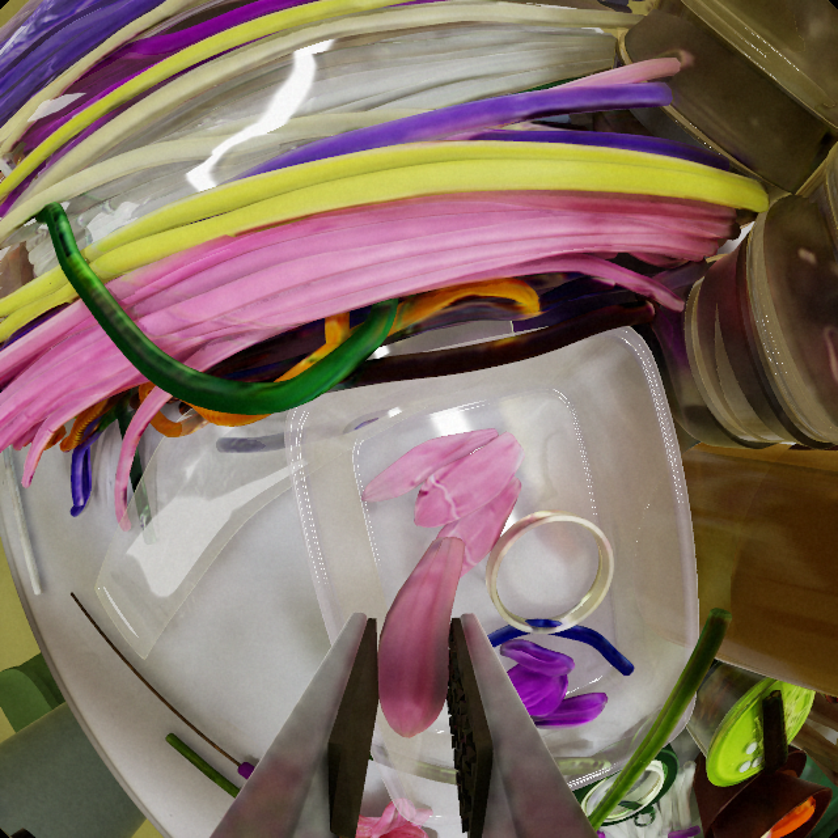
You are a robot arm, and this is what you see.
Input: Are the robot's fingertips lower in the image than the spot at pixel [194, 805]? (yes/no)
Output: No.
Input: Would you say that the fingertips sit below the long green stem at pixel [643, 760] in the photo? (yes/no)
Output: No.
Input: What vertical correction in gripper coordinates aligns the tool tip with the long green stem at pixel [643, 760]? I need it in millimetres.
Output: Down: 61 millimetres.
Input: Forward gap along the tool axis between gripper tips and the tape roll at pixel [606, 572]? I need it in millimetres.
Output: 59 millimetres.
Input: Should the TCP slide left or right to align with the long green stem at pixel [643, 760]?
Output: Right.
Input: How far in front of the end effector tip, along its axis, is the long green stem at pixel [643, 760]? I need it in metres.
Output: 0.009 metres.
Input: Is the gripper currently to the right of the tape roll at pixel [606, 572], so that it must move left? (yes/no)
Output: No.
